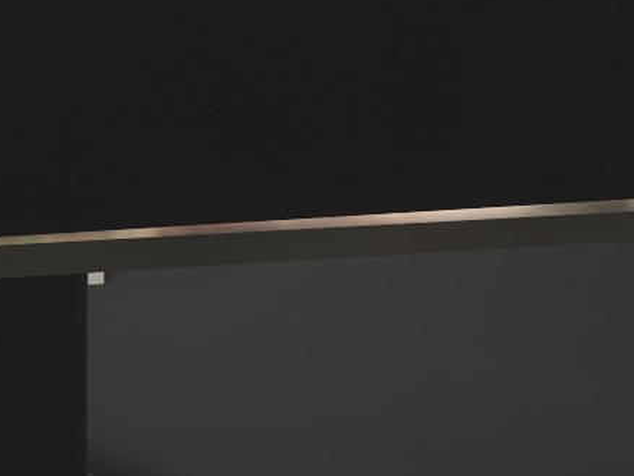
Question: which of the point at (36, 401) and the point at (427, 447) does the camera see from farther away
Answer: point at (427, 447)

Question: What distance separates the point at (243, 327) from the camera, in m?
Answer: 3.46

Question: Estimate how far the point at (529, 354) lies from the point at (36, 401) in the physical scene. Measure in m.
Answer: 1.47

